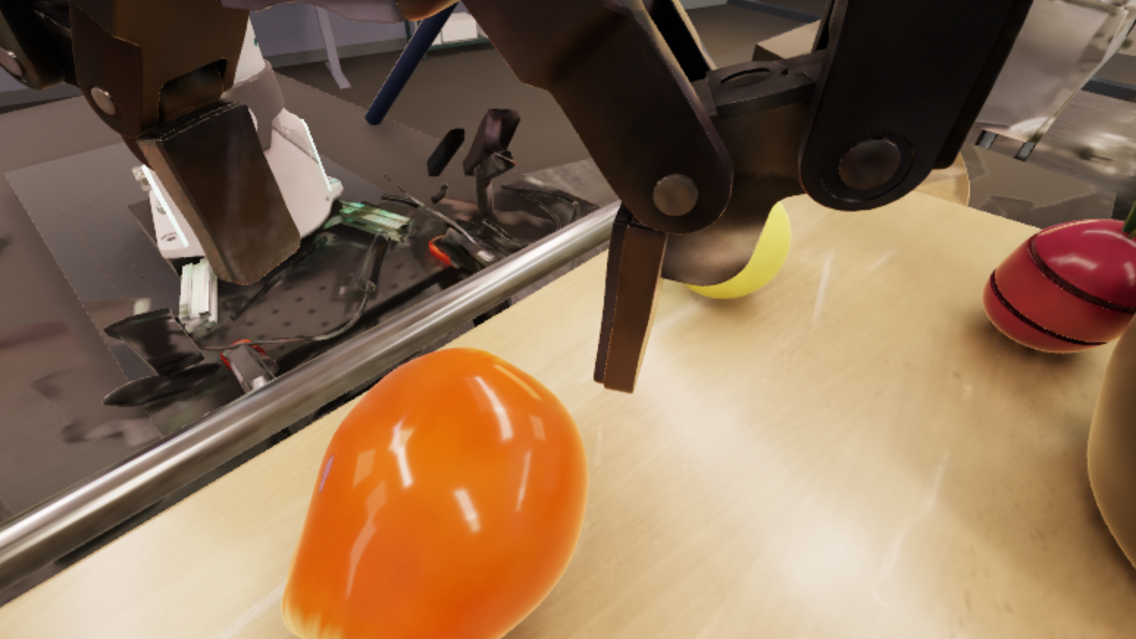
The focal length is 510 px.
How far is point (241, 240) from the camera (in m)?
0.116
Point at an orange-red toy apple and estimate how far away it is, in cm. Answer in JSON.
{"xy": [482, 544], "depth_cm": 11.3}
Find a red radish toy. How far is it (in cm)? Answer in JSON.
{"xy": [1079, 253], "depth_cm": 20.6}
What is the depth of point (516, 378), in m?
0.135
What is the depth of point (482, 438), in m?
0.120
